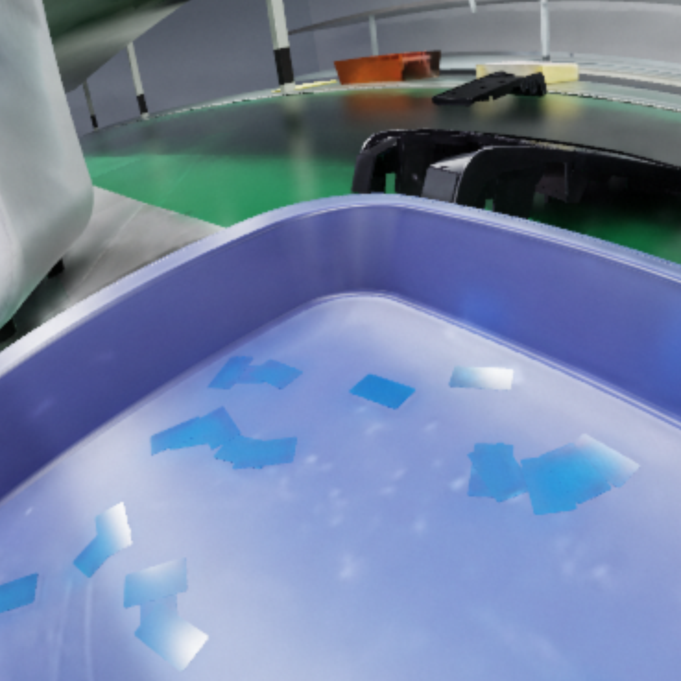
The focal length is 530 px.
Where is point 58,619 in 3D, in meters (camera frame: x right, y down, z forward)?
(-0.057, 0.049, 0.083)

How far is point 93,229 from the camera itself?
35.7 cm

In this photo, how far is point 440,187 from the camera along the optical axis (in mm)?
197

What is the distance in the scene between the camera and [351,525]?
0.09 meters

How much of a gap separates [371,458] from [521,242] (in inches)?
2.39

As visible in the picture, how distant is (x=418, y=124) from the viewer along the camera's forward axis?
0.58 m

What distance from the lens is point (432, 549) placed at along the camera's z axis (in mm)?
80

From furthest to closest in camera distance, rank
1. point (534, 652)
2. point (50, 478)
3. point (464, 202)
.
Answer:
point (464, 202) → point (50, 478) → point (534, 652)

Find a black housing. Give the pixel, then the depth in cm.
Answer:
(530, 167), 20.1 cm

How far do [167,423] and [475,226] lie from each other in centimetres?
9.0

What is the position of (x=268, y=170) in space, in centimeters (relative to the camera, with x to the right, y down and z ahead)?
(-6.6, -15.0, 45.5)

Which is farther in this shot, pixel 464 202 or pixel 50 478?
pixel 464 202

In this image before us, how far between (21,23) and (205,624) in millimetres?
282

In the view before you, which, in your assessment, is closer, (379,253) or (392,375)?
(392,375)

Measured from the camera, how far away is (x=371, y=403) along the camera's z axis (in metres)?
0.12

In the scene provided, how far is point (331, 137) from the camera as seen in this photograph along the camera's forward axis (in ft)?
1.88

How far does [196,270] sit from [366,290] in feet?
0.17

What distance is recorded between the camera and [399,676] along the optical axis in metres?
0.06
